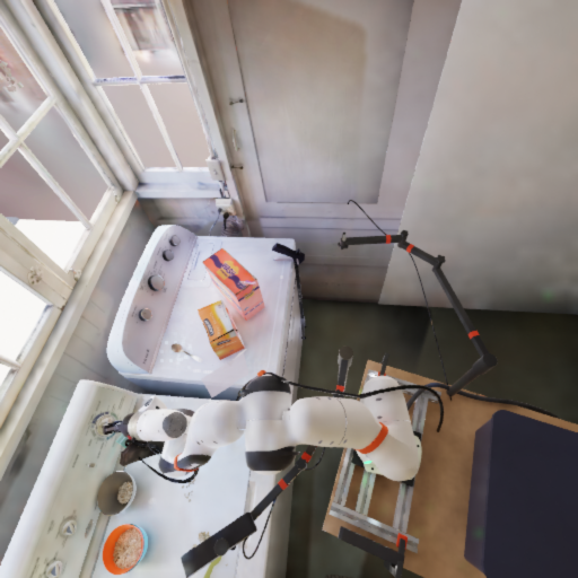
the orange bowl at pixel <112, 537> distance to camera: 1.01 m
the metal bowl at pixel <113, 481> z-depth: 1.12 m
the orange fabric softener box at pixel <222, 340> depth estimate: 1.25 m
the cardboard detergent box at pixel <230, 271> distance to camera: 1.31 m
camera depth of the spot at pixel <322, 233>: 1.85 m
